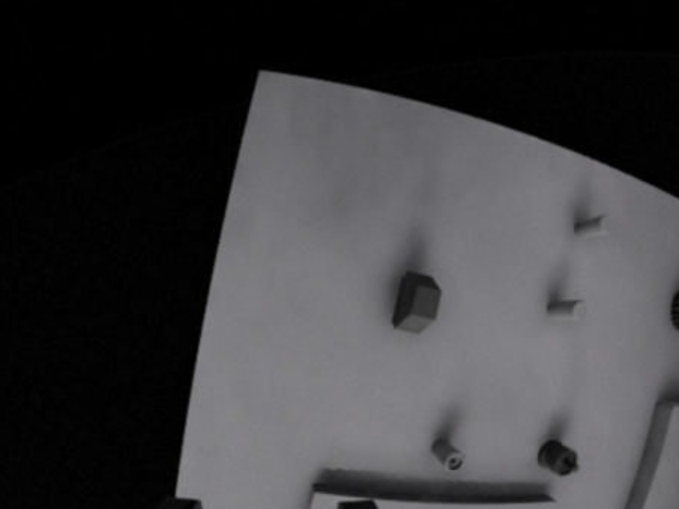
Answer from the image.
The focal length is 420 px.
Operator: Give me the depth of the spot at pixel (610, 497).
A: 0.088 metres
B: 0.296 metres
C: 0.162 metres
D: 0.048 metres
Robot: C
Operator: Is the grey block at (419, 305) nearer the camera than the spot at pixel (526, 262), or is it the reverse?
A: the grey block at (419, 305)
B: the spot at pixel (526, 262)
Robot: A
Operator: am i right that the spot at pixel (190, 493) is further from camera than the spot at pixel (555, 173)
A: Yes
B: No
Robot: B
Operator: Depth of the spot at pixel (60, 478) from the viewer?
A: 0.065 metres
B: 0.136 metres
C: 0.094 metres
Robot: B
